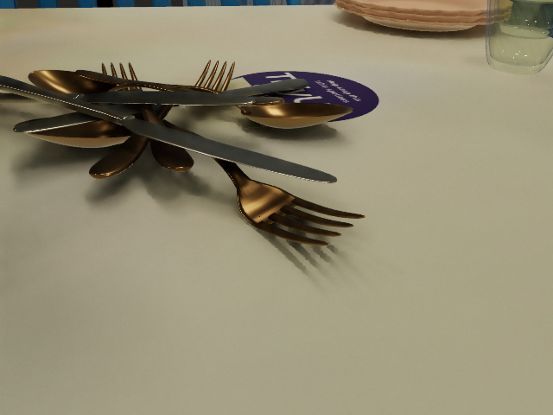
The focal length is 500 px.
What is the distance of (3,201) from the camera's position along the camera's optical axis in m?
0.230

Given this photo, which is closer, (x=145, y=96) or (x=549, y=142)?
(x=145, y=96)

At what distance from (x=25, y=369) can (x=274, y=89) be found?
0.872 feet

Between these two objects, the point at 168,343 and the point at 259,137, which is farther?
the point at 259,137

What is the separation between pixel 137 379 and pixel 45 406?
2.5 centimetres

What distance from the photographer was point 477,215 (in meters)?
0.234

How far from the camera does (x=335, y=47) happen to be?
519 millimetres

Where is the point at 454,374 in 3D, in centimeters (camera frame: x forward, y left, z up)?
(15.2, -5.4, -5.1)

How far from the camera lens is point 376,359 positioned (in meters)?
0.156

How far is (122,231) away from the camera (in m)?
0.212

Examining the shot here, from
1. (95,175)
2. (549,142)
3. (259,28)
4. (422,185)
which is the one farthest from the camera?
(259,28)

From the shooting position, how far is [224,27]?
1.935 ft

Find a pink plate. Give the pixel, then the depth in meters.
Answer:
(409,24), 0.596 meters

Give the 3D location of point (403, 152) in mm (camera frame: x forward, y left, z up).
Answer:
(294, -75, 32)

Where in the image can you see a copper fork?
(253, 195)

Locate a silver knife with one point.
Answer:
[123, 120]

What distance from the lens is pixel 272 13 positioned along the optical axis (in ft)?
2.240

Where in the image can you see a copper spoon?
(302, 116)

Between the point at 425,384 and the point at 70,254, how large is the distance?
0.139 m

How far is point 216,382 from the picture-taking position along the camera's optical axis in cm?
14.6

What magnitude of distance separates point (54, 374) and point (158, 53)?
0.384m
